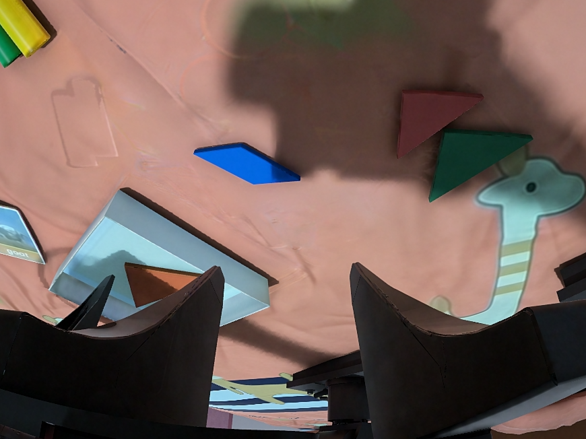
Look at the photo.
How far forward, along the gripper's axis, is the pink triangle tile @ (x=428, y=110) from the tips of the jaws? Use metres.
0.069 m
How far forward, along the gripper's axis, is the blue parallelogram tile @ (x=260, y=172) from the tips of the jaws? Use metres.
0.076 m
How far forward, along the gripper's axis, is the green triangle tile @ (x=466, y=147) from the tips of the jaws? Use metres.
0.067 m
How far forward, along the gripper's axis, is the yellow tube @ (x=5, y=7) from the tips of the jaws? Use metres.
0.061 m
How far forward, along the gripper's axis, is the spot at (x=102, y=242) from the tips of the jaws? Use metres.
0.084 m
